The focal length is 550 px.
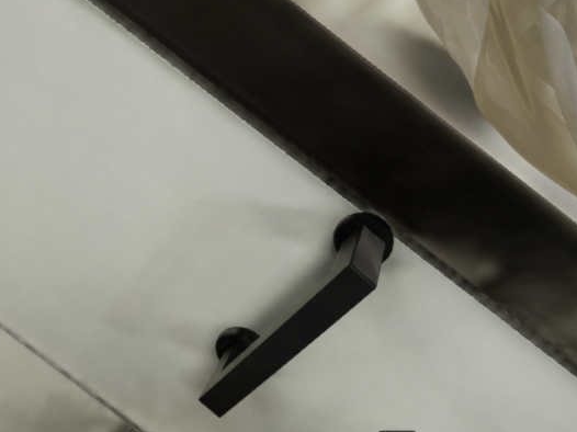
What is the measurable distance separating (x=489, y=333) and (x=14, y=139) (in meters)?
0.192

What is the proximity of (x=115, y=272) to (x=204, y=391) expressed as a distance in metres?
0.063

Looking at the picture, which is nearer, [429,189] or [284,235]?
[429,189]

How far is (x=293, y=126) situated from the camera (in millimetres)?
173

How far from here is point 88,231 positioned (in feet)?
0.723

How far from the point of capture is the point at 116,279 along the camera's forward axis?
228 millimetres

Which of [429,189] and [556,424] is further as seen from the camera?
[556,424]

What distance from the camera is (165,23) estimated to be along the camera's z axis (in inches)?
6.60

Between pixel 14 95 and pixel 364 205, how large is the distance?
5.38 inches

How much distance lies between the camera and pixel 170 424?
261mm

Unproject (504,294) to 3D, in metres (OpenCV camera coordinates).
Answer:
(0.069, 0.025, 0.181)

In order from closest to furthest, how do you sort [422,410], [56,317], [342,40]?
[342,40], [422,410], [56,317]

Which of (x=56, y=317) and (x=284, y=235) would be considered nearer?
(x=284, y=235)

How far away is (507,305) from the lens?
183 millimetres

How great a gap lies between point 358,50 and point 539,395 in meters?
0.139

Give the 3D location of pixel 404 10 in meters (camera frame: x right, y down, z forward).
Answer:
(0.061, -0.109, 0.287)

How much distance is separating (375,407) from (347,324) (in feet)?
0.134

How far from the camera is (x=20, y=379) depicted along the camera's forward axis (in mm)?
276

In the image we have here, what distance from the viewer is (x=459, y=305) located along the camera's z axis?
194 mm

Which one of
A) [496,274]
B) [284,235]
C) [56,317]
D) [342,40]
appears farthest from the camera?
[56,317]

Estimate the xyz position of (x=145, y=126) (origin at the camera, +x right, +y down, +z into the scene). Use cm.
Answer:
(-5.1, -3.2, 19.2)

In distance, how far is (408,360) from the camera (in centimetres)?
21.0

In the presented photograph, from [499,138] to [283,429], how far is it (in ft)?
0.495
